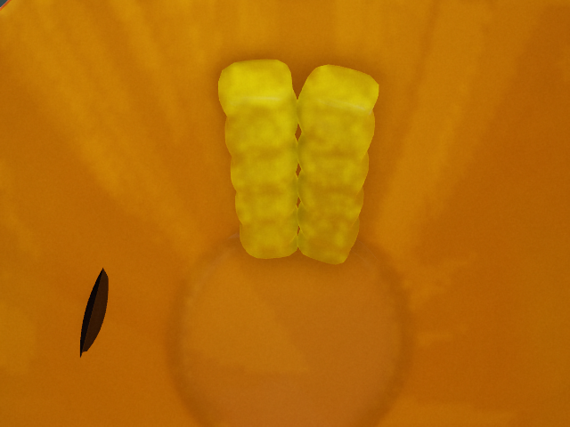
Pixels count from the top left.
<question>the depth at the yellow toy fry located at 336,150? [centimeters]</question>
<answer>10.3 cm</answer>
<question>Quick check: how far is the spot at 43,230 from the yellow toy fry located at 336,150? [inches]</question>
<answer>1.8 in</answer>
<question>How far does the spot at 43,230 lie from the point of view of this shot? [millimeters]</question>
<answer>89 mm</answer>
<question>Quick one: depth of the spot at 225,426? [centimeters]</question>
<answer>12.8 cm</answer>
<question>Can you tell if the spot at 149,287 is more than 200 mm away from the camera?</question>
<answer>No</answer>
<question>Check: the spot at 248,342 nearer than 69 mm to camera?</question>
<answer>No</answer>
